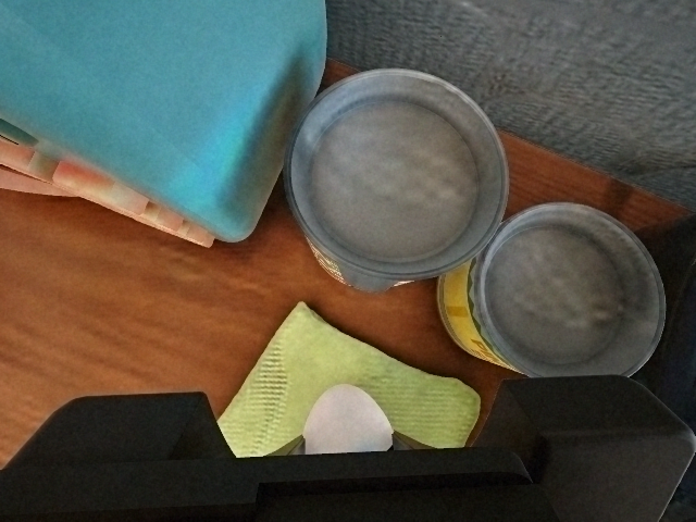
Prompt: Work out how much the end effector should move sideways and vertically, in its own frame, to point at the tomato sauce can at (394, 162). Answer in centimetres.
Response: right: 1.7 cm, up: 11.1 cm

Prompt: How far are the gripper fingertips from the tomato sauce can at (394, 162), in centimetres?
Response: approx 11.3 cm

